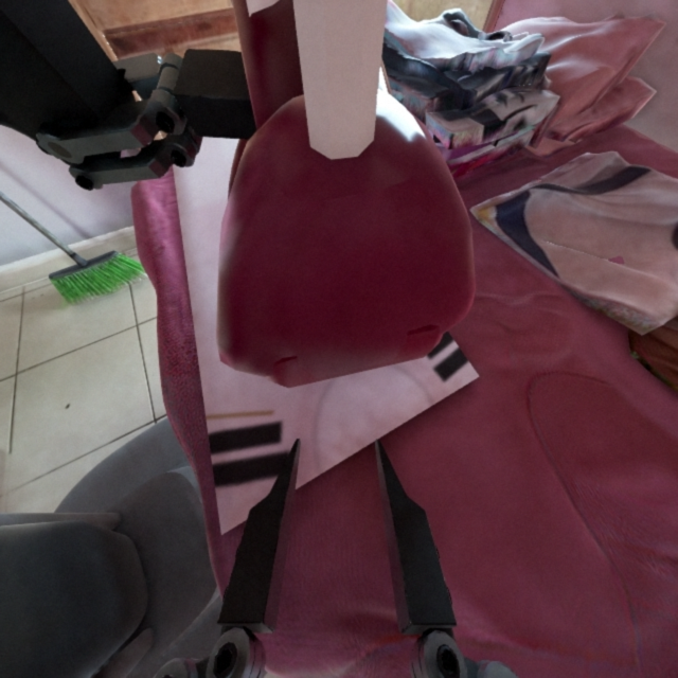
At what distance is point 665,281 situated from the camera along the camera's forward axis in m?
0.19

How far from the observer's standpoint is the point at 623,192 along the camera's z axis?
0.810 feet

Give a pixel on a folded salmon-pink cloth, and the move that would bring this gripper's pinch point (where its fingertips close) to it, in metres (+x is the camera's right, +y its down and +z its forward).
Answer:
(589,99), offset (0.318, -0.357, 0.163)

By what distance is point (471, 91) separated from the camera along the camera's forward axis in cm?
21.3

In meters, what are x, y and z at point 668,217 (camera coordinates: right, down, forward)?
(0.351, -0.129, 0.233)

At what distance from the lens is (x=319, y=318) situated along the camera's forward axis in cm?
6.2

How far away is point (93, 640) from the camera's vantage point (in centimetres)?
19.7

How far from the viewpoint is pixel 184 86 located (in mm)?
70

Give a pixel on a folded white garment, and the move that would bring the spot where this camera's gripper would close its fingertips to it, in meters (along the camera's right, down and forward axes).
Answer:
(404, 30), offset (0.072, -0.392, 0.126)

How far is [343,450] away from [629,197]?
403mm

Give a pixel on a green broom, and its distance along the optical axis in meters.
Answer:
(112, 275), 1.007 meters

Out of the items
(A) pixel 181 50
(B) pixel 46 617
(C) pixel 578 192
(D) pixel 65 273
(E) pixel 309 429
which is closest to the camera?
(E) pixel 309 429

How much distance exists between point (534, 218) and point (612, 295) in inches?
4.10

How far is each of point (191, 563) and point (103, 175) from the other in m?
0.55

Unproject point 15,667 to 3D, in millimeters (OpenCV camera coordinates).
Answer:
(-208, 211, 141)

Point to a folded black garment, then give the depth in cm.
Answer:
(519, 73), 23.5 cm

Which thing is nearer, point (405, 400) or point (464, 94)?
point (405, 400)

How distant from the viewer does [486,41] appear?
0.26 metres

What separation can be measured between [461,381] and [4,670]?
0.34 m

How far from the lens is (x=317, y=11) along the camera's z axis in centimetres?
2.1

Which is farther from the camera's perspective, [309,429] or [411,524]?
[309,429]
